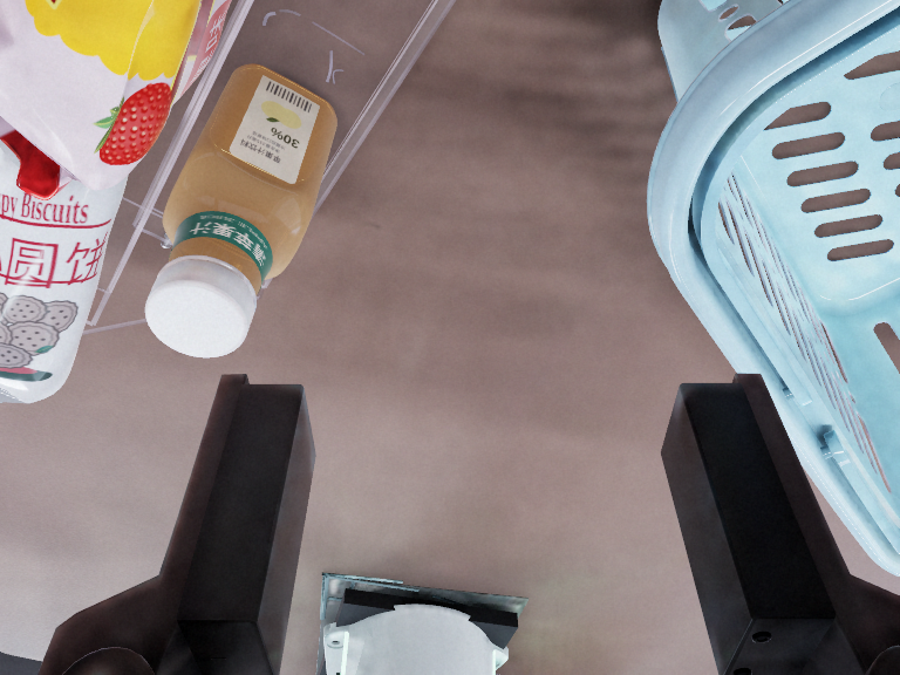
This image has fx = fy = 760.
Robot, how far forward along the approach axis is point <590, 284> from your fingertips?
[1] 282 mm [2] 135 mm
1

Lateral shift needed to align the end effector with the blue basket at <818, 34>?
[1] 90 mm to the right [2] 90 mm to the left
1

What is the projected distance from the fingertips to the juice bottle at <226, 206> along the approach direction?
[1] 161 mm [2] 297 mm
1

What direction, left or right, puts the gripper in line with point <258, 245>?
[1] left [2] right
1

